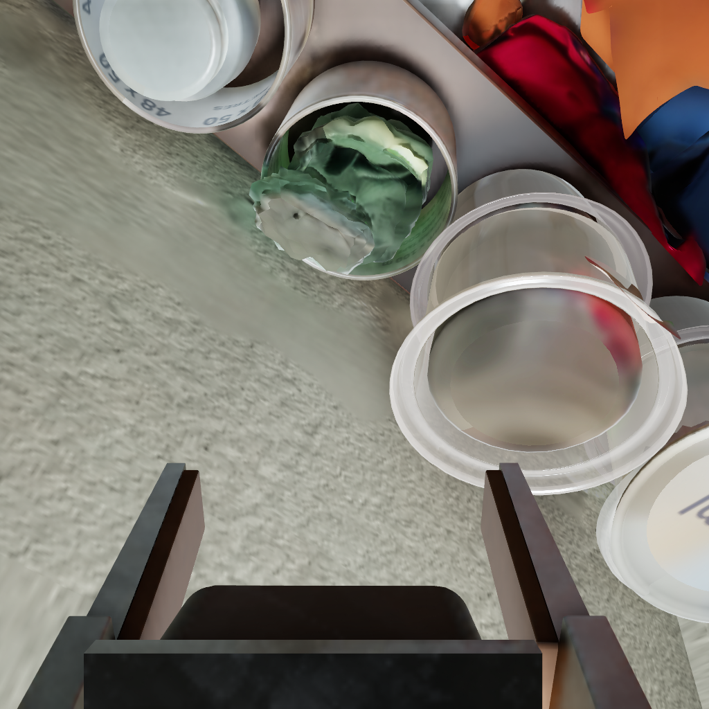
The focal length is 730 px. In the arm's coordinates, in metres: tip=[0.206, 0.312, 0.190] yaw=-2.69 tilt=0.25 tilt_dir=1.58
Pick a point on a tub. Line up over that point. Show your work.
Tub: at (505, 318)
Where the gripper would land: (400, 136)
Gap right in the picture ~ 0.046 m
Gap up in the picture ~ -0.034 m
Picture right, in the arm's axes = (cos(yaw), sin(yaw)) = (cos(-2.69), sin(-2.69)) = (-0.900, -0.436)
Picture up, in the arm's axes = (-sin(yaw), cos(yaw)) = (0.436, -0.900)
Move = gap right * picture right + gap up * picture up = 0.046 * (-0.900, -0.436) + (-0.034) * (0.436, -0.900) = (-0.056, 0.011) m
New position = tip + move = (0.206, 0.312) + (-0.056, 0.011) = (0.150, 0.323) m
Distance to move = sqrt((-0.056)**2 + 0.011**2) = 0.057 m
Lined up before the move (within 0.02 m)? 0.057 >= 0.02, so no
